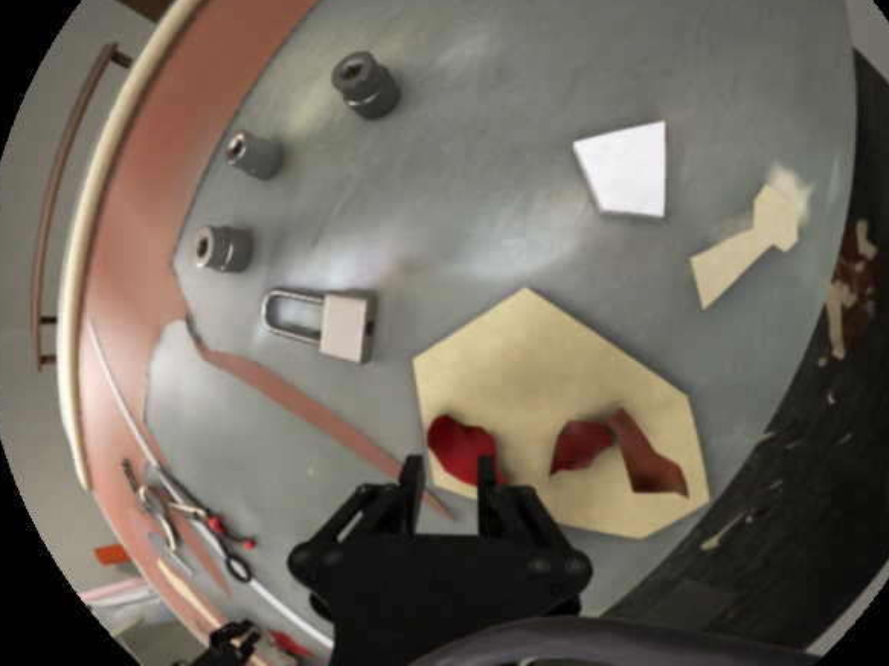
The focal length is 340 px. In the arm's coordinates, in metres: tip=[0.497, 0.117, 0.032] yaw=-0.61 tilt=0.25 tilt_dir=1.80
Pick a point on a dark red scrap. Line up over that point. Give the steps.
Dark red scrap: at (580, 456)
Spot straight below the gripper: (478, 422)
Offset right in the picture: about 0.066 m
Offset up in the picture: about -0.021 m
Picture right, in the arm's axes = (cos(yaw), sin(yaw)) = (cos(-0.61), sin(-0.61)) = (0.820, -0.573)
Picture up, in the arm's axes = (-sin(yaw), cos(yaw)) = (0.573, 0.820)
Move = offset right * picture right + offset up * picture up = 0.066 * (0.820, -0.573) + (-0.021) * (0.573, 0.820) = (0.042, -0.055) m
Target = tip + move = (0.497, 0.117) + (0.042, -0.055) = (0.539, 0.062) m
Length of the move = sqrt(0.042^2 + (-0.055)^2) = 0.069 m
Already lined up (within 0.02 m)? 0.069 >= 0.02, so no
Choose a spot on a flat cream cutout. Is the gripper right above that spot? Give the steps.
Flat cream cutout: at (726, 261)
Spot straight below the gripper: (478, 422)
Offset right in the picture: about 0.167 m
Offset up in the picture: about 0.103 m
Picture right, in the arm's axes = (cos(yaw), sin(yaw)) = (cos(-0.61), sin(-0.61)) = (0.820, -0.573)
Picture up, in the arm's axes = (-sin(yaw), cos(yaw)) = (0.573, 0.820)
Move = offset right * picture right + offset up * picture up = 0.167 * (0.820, -0.573) + 0.103 * (0.573, 0.820) = (0.196, -0.011) m
Target = tip + move = (0.497, 0.117) + (0.196, -0.011) = (0.693, 0.106) m
Length of the move = sqrt(0.196^2 + (-0.011)^2) = 0.196 m
Lined up (within 0.02 m)? 0.196 >= 0.02, so no
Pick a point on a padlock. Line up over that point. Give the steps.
Padlock: at (345, 310)
Spot straight below the gripper: (478, 422)
Offset right in the picture: about -0.088 m
Offset up in the picture: about 0.072 m
Picture right, in the arm's axes = (cos(yaw), sin(yaw)) = (cos(-0.61), sin(-0.61)) = (0.820, -0.573)
Picture up, in the arm's axes = (-sin(yaw), cos(yaw)) = (0.573, 0.820)
Move = offset right * picture right + offset up * picture up = -0.088 * (0.820, -0.573) + 0.072 * (0.573, 0.820) = (-0.031, 0.109) m
Target = tip + move = (0.497, 0.117) + (-0.031, 0.109) = (0.466, 0.226) m
Length of the move = sqrt((-0.031)^2 + 0.109^2) = 0.113 m
Already lined up (within 0.02 m)? 0.113 >= 0.02, so no
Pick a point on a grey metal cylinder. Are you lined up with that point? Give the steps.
Grey metal cylinder: at (215, 247)
Spot straight below the gripper: (478, 422)
Offset right in the picture: about -0.206 m
Offset up in the picture: about 0.121 m
Picture right, in the arm's axes = (cos(yaw), sin(yaw)) = (cos(-0.61), sin(-0.61)) = (0.820, -0.573)
Picture up, in the arm's axes = (-sin(yaw), cos(yaw)) = (0.573, 0.820)
Move = offset right * picture right + offset up * picture up = -0.206 * (0.820, -0.573) + 0.121 * (0.573, 0.820) = (-0.100, 0.217) m
Target = tip + move = (0.497, 0.117) + (-0.100, 0.217) = (0.397, 0.334) m
Length of the move = sqrt((-0.100)^2 + 0.217^2) = 0.239 m
Lined up (within 0.02 m)? 0.239 >= 0.02, so no
